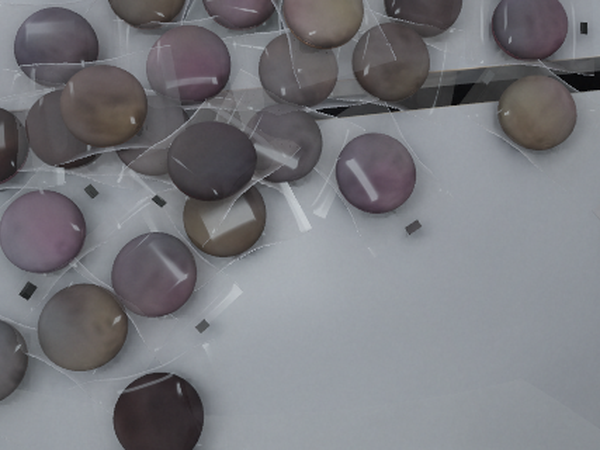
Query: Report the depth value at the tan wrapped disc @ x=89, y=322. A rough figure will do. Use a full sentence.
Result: The tan wrapped disc @ x=89, y=322 lies at roughly 0.35 m from the camera.
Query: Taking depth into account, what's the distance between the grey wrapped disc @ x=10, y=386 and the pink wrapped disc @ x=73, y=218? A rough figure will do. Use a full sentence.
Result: A string stretched from the grey wrapped disc @ x=10, y=386 to the pink wrapped disc @ x=73, y=218 would measure 0.09 m.
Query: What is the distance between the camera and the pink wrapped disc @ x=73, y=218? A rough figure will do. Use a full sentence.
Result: In this image, the depth of the pink wrapped disc @ x=73, y=218 is roughly 0.36 m.
